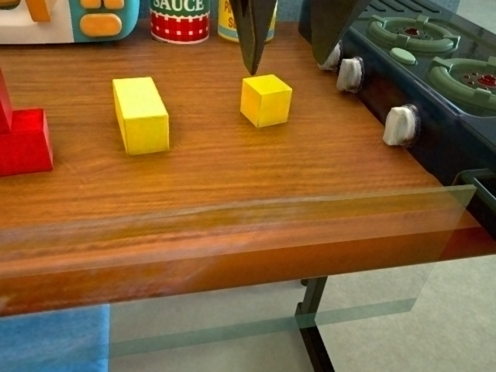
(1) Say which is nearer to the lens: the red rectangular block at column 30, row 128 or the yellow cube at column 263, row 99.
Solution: The red rectangular block is nearer the lens.
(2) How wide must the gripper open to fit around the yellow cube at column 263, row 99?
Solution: I'd estimate 0.040 m.
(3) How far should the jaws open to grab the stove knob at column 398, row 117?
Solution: Close to 0.022 m.
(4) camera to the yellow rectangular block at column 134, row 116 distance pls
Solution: It's 0.274 m away.
